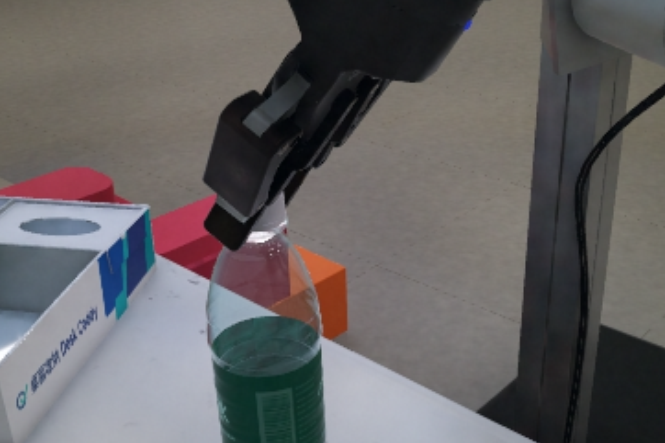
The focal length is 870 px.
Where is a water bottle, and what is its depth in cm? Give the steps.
Pixel: (247, 353)
Opposite edges: (213, 373), (321, 359)
Size in the image = √((321 - 213)² + (373 - 359)²) = 109 px
Real size ≈ 5.8 cm
Depth = focal length · real size / size in the image = 870 · 5.8 / 109 = 46.3 cm
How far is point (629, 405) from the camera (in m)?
1.37
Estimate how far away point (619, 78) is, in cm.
100.6
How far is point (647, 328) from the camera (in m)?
1.78
